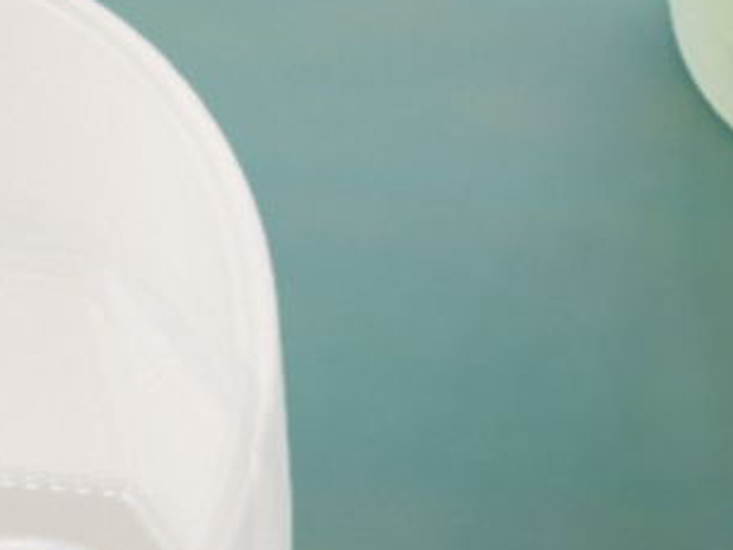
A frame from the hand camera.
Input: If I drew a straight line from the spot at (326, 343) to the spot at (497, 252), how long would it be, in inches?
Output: 1in
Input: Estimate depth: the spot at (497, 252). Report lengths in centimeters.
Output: 27cm
